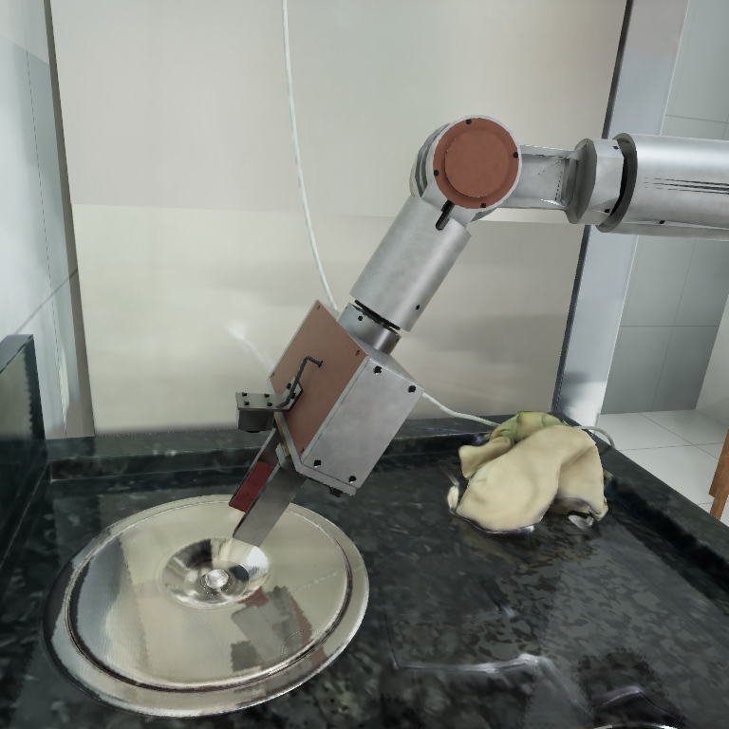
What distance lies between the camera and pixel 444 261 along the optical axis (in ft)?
1.253

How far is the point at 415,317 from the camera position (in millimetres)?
394

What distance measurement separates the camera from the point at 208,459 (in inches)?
23.25

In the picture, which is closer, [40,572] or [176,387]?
[40,572]

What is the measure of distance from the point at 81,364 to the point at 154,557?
539 millimetres

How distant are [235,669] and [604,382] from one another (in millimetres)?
714

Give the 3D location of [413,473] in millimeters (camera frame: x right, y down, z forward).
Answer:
(53, 118, 618)

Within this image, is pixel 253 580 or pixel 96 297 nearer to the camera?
pixel 253 580

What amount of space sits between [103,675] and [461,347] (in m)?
0.568

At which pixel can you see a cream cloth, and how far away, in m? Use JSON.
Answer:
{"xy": [507, 489], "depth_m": 0.531}

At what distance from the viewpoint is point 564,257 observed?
78.8cm

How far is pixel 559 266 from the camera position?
79.0cm

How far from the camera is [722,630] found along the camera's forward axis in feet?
1.408

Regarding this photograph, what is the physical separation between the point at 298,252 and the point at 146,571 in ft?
1.274

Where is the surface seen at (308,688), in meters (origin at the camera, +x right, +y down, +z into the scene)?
(-0.035, 0.201, 0.354)

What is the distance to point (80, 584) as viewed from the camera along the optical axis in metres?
0.416

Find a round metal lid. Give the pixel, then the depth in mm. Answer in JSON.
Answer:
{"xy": [173, 633], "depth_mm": 377}

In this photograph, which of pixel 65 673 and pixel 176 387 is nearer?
pixel 65 673

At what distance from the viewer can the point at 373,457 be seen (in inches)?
14.04
